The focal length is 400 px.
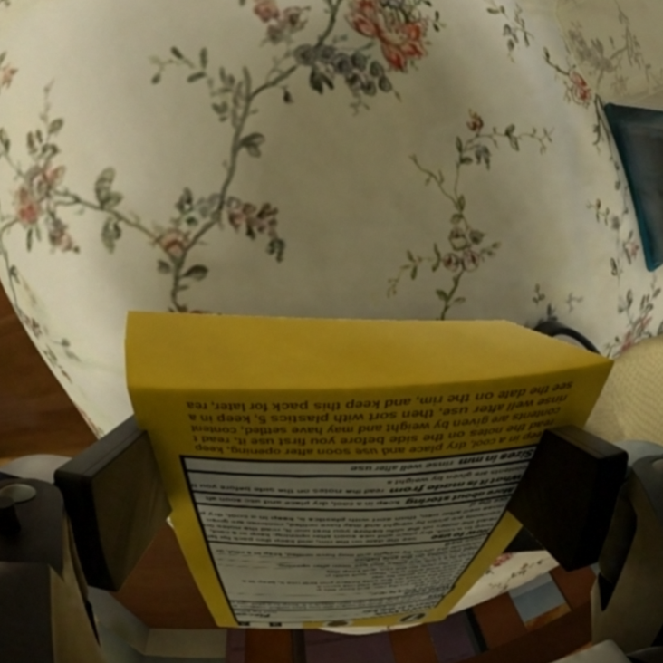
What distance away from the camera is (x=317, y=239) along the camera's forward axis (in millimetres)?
150

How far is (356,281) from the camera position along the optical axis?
15.8cm

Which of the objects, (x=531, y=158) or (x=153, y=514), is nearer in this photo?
(x=153, y=514)

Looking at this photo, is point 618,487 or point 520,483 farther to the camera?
point 520,483

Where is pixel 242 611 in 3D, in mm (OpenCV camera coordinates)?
(-24, 83, 95)

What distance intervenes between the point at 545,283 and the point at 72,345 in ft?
0.752

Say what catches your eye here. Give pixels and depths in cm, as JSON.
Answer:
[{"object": "yellow package", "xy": [387, 450], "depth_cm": 6.5}]

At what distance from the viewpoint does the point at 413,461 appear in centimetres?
6.7

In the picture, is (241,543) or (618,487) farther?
(241,543)

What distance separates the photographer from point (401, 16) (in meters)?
0.122

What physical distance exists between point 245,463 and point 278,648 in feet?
1.359

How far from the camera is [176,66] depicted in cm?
11.6

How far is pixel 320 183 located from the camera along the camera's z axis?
143mm

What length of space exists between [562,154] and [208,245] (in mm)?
168

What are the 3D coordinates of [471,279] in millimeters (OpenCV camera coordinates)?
(61, -22, 167)

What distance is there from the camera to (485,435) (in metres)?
0.064

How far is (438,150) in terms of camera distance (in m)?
0.147

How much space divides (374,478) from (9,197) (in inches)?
7.21
